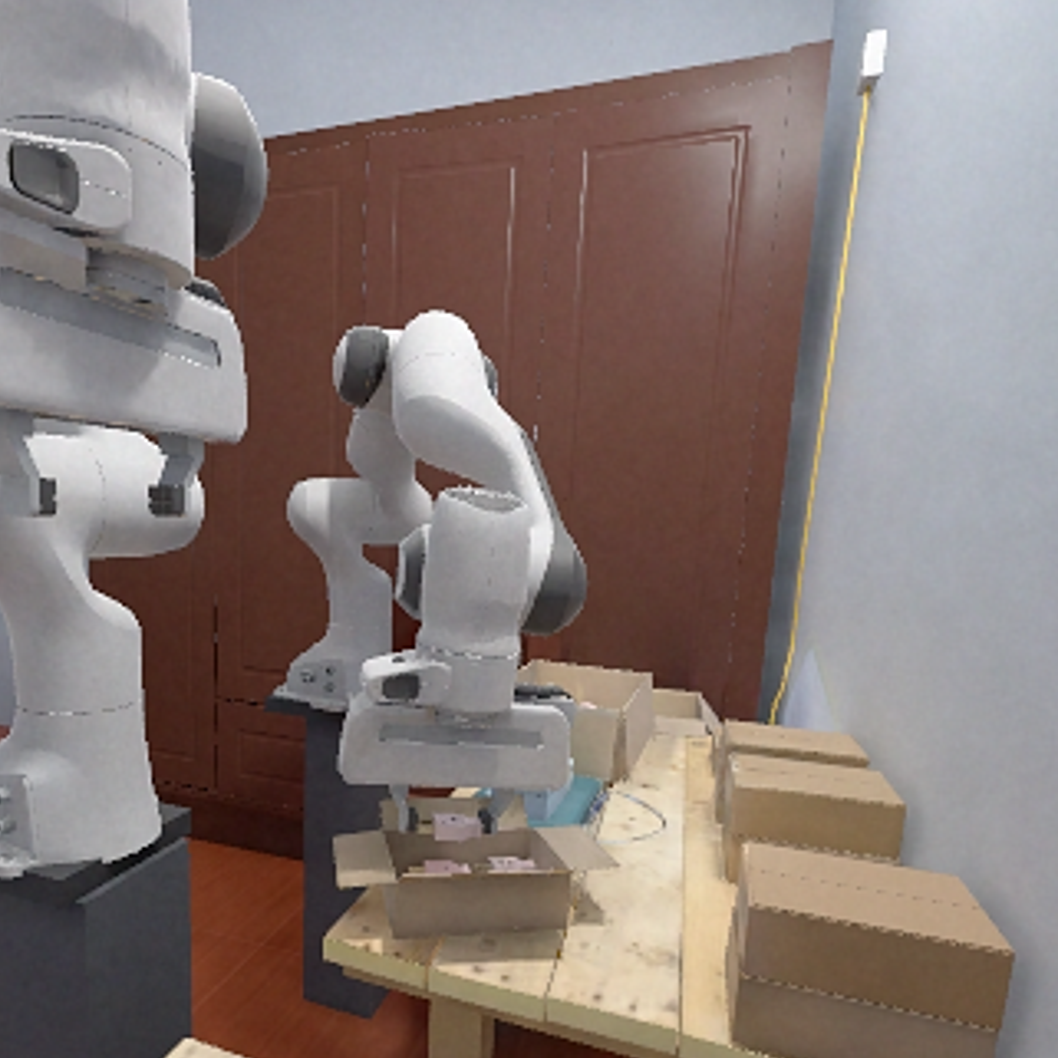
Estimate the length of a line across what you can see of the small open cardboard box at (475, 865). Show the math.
True size ~ 24.4 cm
Opposite edges: (336, 873), (612, 859)
Apparent size = sqrt((612 - 336)**2 + (873 - 859)**2) = 276 px
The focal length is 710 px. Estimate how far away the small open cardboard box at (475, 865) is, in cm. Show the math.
Distance from the camera = focal length * true size / apparent size = 710 * 24.4 / 276 = 62.8 cm
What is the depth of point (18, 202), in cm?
27.8
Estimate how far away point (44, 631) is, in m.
0.63
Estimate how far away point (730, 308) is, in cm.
136.1
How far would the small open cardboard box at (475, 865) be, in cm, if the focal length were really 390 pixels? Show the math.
Distance from the camera = focal length * true size / apparent size = 390 * 24.4 / 276 = 34.5 cm
